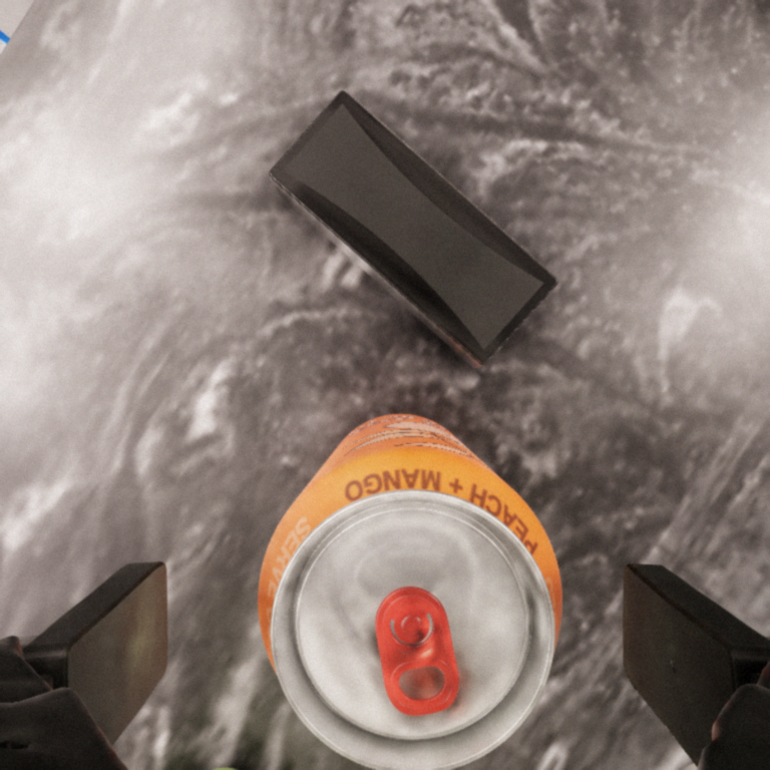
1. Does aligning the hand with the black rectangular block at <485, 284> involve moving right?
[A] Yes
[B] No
A
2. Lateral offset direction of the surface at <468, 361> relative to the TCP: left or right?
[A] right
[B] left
A
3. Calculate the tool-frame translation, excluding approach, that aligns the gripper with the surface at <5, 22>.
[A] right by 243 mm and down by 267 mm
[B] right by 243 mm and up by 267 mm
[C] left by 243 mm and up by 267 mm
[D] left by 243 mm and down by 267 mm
C
